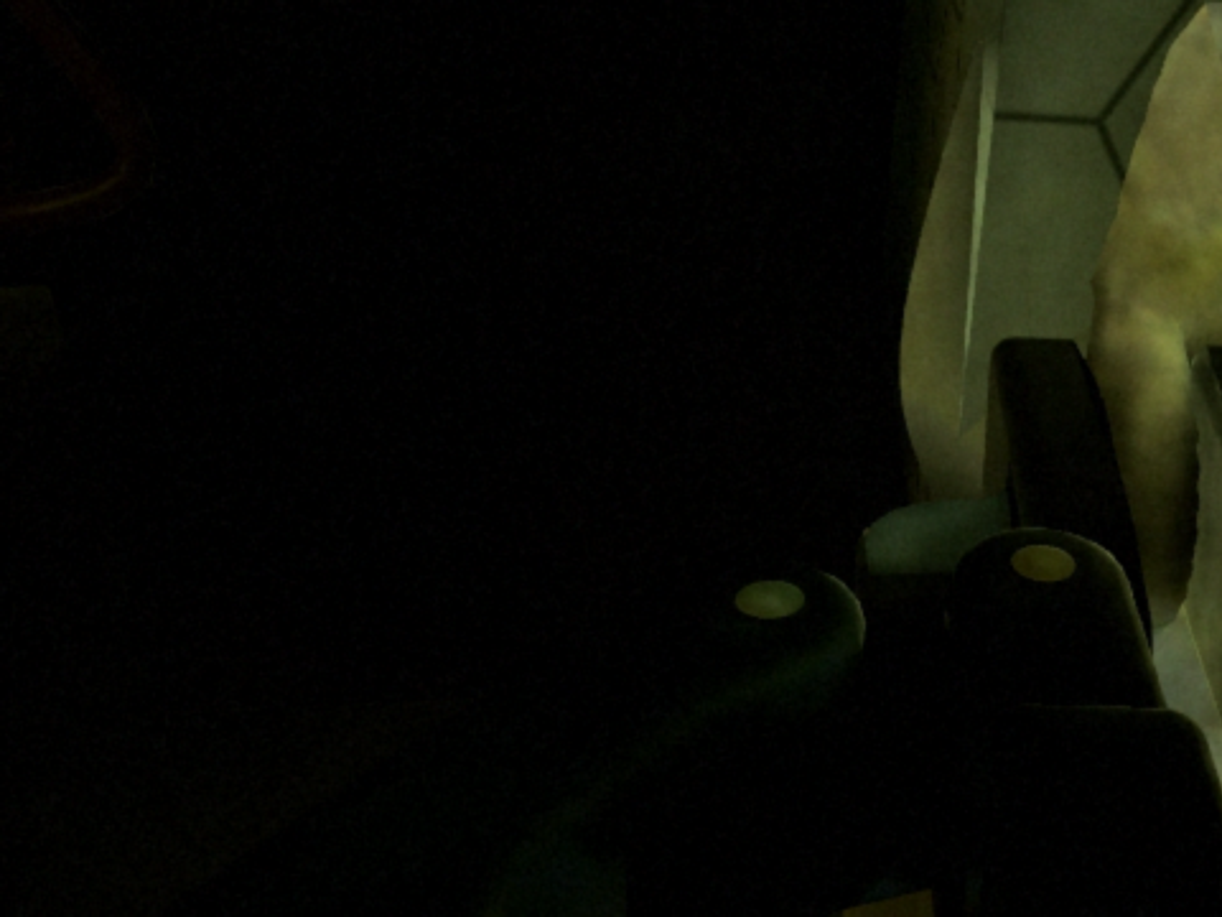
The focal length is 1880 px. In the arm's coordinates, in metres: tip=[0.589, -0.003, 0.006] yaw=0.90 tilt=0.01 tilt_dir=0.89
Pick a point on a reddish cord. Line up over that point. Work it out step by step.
Reddish cord: pixel (126, 184)
Spot straight below the gripper: (1063, 276)
Error right in the picture ≈ -0.144 m
Error up in the picture ≈ -0.036 m, after correcting for the viewing angle (in raw pixels, the point is above the landing spot)
Picture right, in the arm's axes = (cos(yaw), sin(yaw)) = (cos(0.90), sin(0.90)) = (0.622, 0.783)
Picture up, in the arm's axes = (-sin(yaw), cos(yaw)) = (-0.783, 0.622)
Move = error right · picture right + error up · picture up = -0.144 · (0.622, 0.783) + (-0.036) · (-0.783, 0.622) = (-0.061, -0.135) m
Goal = tip + move = (0.589, -0.003) + (-0.061, -0.135) = (0.528, -0.138) m
Length of the move = √((-0.061)² + (-0.135)²) = 0.148 m
Lined up to begin with (within 0.02 m)? 0.148 ≥ 0.02, so no
